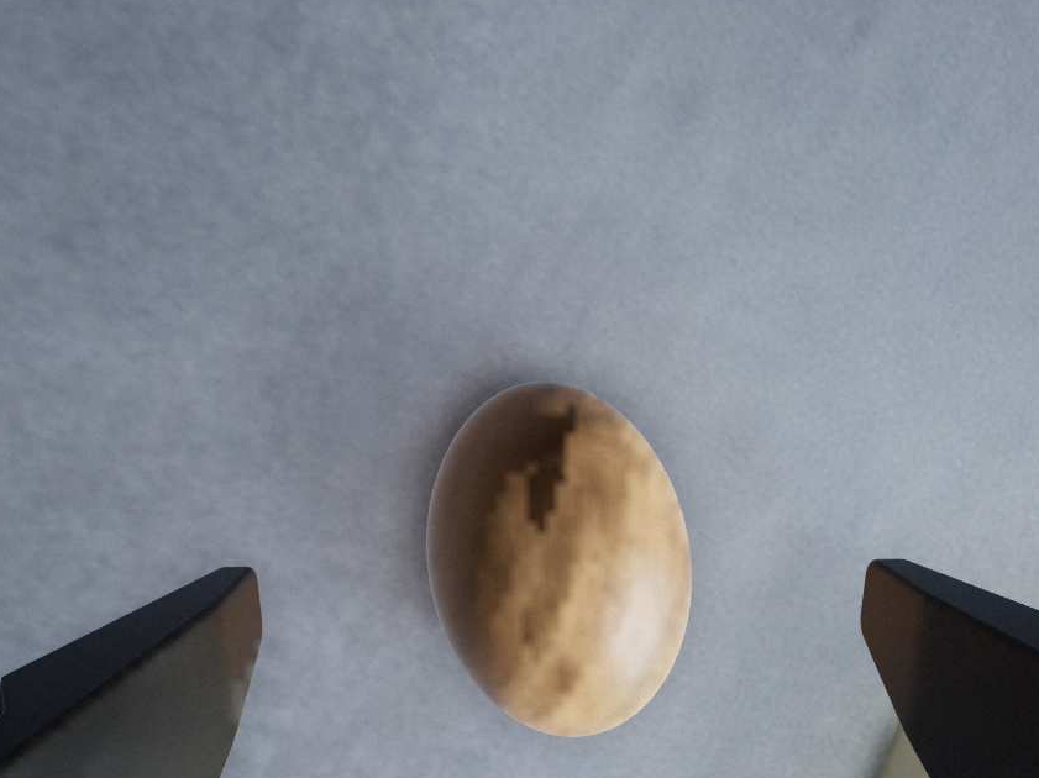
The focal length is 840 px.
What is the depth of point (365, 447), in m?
0.149
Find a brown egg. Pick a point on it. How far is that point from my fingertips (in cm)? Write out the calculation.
Where the fingertips would meet: pixel (560, 602), depth ≈ 10.8 cm
Brown egg: pixel (559, 481), depth ≈ 12.1 cm
Forward = object depth - fingertip depth = 12.1 - 10.8 = 1.3 cm
Right of the fingertips ≈ 0.1 cm
Down from the fingertips ≈ -1.4 cm
Straight-line distance = √(forward² + right² + down²) = √(1.3² + 0.1² + (-1.4)²) = 1.9 cm
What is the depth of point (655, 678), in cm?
13.0
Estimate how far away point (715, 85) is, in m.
0.158
